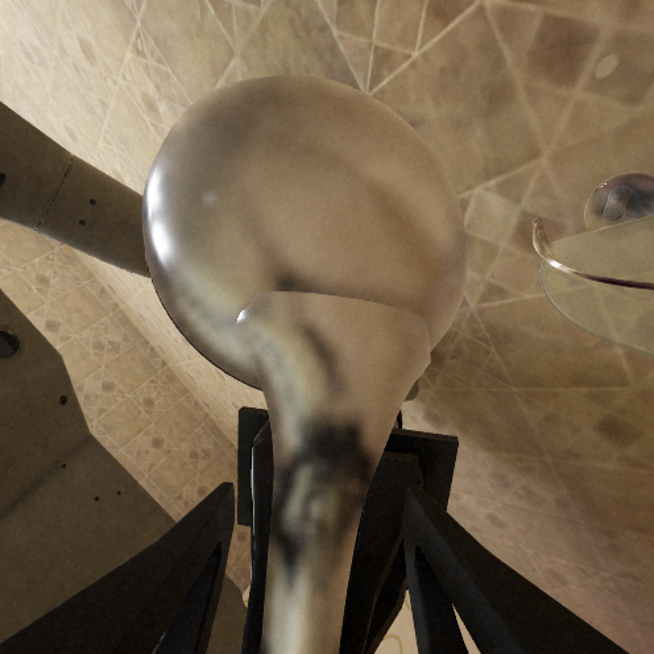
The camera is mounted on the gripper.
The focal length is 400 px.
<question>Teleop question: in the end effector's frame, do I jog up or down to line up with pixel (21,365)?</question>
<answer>down</answer>
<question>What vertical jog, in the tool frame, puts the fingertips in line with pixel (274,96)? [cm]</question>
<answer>up by 10.1 cm</answer>
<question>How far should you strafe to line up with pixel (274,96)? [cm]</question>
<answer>left by 1.1 cm</answer>
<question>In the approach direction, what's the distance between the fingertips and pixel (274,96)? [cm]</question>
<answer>roughly 2.5 cm</answer>
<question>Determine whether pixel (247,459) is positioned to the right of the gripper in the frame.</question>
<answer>nope</answer>
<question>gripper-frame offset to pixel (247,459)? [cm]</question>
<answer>left by 3.7 cm, then down by 4.5 cm, then forward by 7.3 cm</answer>
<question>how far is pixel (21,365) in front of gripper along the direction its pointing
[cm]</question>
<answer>roughly 20.2 cm</answer>
